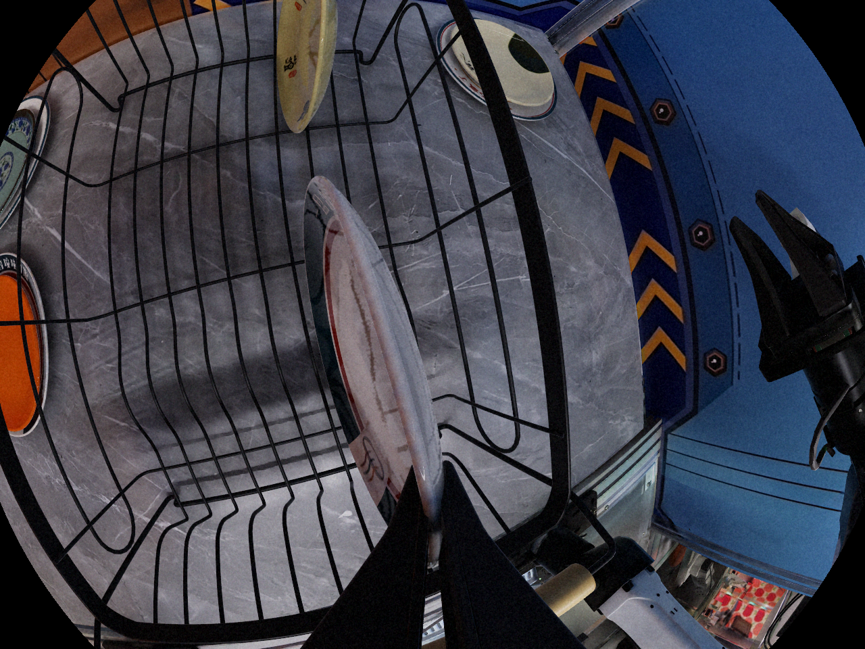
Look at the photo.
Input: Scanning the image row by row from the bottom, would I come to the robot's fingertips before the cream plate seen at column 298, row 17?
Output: Yes.
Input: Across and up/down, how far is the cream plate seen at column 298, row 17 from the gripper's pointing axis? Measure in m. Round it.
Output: It's 0.11 m to the left and 0.24 m up in the gripper's frame.
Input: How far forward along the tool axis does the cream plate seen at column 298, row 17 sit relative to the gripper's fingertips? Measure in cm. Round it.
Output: It's 21 cm.
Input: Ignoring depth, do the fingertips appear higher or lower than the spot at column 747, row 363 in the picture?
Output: The fingertips are lower in the picture.
